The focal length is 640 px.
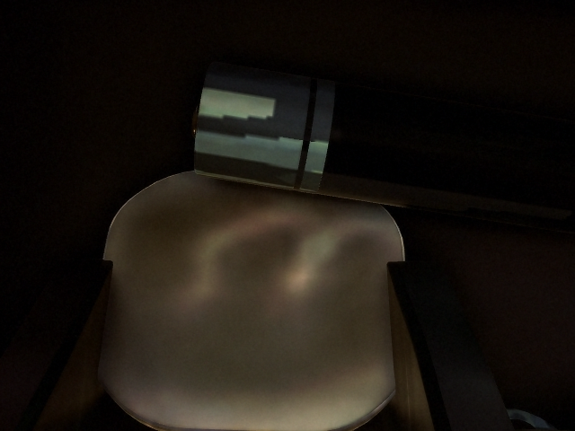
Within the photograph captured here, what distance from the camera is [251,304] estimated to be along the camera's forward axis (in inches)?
3.02

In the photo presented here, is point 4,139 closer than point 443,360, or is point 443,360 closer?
point 443,360

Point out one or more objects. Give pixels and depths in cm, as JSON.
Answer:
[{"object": "battery", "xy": [269, 140], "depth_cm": 7.3}]

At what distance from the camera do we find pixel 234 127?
0.073m

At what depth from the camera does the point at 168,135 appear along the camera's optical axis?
0.087 meters

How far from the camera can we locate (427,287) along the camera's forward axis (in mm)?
74

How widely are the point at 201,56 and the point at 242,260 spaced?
1.09 inches

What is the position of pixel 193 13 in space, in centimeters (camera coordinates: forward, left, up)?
(8.3, 1.2, 2.6)

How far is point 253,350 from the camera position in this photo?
0.074m

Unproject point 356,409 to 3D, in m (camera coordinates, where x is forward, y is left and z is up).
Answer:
(0.071, -0.008, -0.021)

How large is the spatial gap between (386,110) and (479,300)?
0.036m

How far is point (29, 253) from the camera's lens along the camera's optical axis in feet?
0.305

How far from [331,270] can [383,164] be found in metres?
0.015

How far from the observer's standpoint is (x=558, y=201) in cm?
7.6

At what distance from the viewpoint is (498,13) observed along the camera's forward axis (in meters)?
0.082

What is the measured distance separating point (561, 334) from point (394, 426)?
0.125 feet
